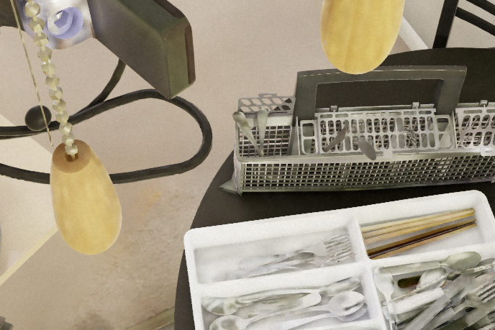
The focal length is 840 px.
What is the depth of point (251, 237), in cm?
137.8
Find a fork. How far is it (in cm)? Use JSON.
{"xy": [317, 247], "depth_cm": 137.2}
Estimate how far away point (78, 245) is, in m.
0.208
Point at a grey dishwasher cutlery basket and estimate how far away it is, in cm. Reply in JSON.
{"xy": [444, 136], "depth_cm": 141.4}
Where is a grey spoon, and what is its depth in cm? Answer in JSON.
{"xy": [456, 261], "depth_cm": 134.0}
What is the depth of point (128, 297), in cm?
208.6
